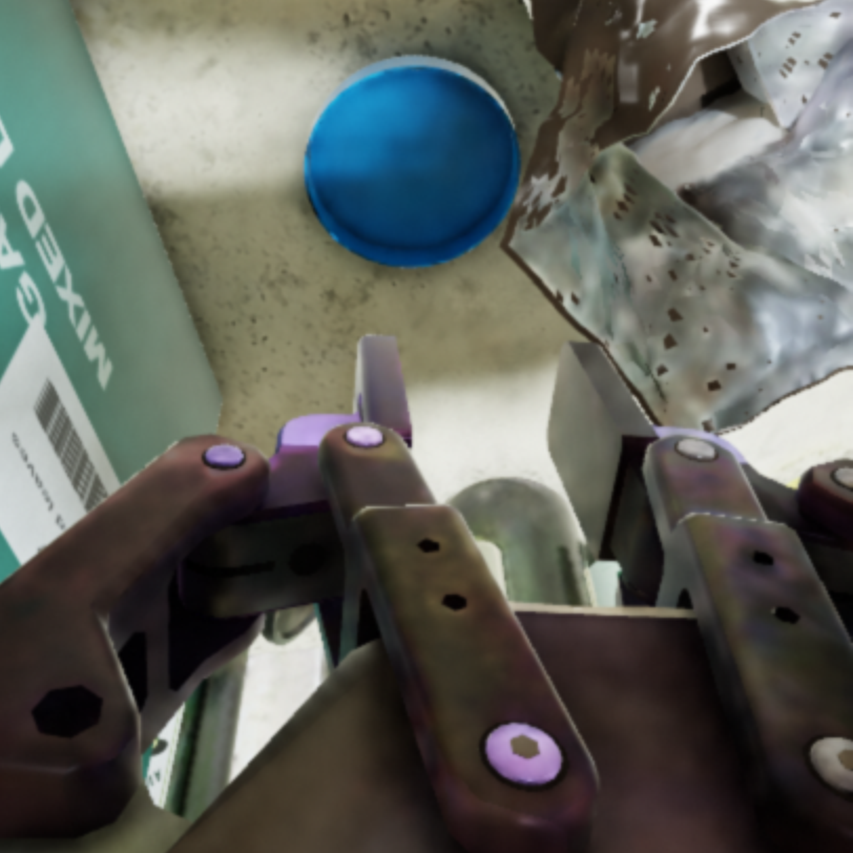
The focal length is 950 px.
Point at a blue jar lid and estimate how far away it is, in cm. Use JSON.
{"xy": [408, 133], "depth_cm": 42.5}
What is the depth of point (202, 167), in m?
0.442
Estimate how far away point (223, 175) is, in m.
0.444
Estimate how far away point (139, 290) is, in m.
0.421
